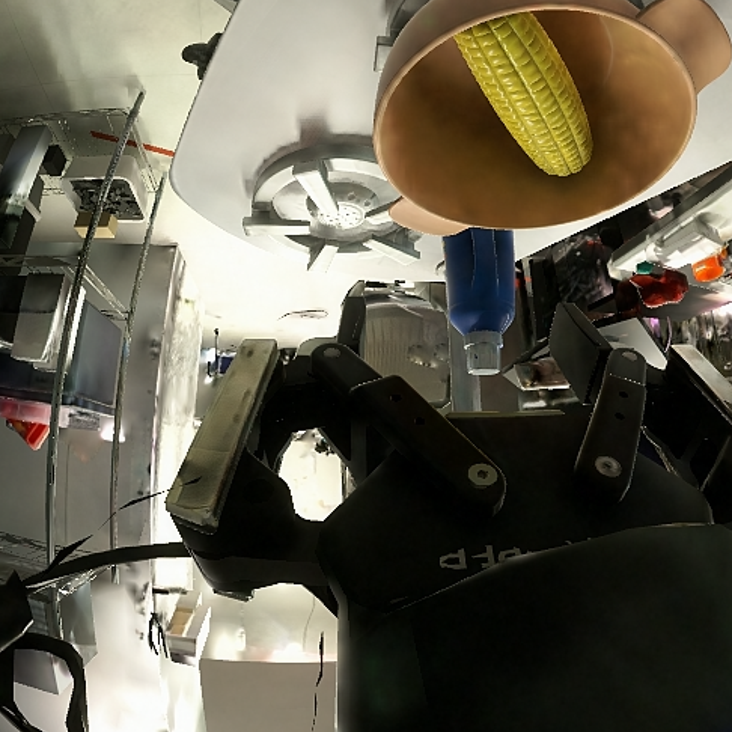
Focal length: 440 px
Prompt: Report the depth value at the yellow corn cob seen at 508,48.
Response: Approximately 10.4 centimetres.

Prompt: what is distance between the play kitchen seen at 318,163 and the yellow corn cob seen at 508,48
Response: Approximately 14.8 centimetres.

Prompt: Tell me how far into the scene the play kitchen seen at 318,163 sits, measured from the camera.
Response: Approximately 23.3 centimetres.

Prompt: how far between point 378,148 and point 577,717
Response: Approximately 15.5 centimetres.

